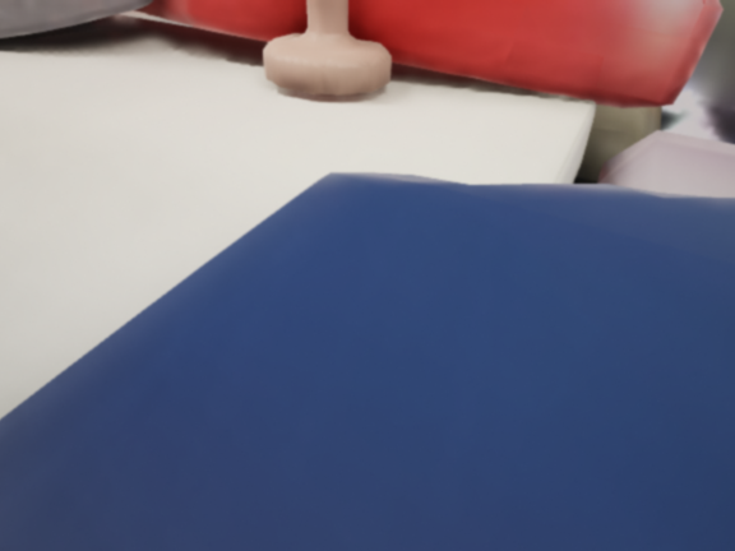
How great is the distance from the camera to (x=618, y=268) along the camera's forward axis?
0.257ft

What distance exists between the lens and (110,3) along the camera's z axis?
243 mm

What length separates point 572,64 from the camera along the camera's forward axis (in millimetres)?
214

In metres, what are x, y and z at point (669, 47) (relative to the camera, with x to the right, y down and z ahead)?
(0.121, -0.091, 0.205)

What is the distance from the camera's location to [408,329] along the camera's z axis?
0.212ft

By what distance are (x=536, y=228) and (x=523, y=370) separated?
34 mm

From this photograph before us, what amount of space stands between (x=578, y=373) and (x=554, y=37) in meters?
0.19

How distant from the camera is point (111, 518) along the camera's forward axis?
45 millimetres

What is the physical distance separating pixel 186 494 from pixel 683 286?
0.233 feet

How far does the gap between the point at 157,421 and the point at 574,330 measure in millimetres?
49

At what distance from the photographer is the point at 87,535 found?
0.142 ft

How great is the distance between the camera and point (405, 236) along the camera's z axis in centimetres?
8.2

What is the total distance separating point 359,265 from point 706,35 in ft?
0.68

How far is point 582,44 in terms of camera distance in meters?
0.21

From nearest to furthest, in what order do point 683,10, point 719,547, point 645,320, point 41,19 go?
point 719,547, point 645,320, point 683,10, point 41,19

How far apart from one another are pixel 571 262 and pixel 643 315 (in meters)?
0.01

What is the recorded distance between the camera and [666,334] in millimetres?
67

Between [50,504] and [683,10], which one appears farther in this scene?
[683,10]

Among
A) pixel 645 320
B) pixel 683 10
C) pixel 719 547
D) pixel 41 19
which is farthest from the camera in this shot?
pixel 41 19

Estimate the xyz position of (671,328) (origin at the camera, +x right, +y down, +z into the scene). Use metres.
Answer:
(0.040, 0.007, 0.068)

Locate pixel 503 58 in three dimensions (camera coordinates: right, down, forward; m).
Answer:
(0.057, -0.091, 0.217)

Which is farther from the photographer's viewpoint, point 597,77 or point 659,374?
point 597,77
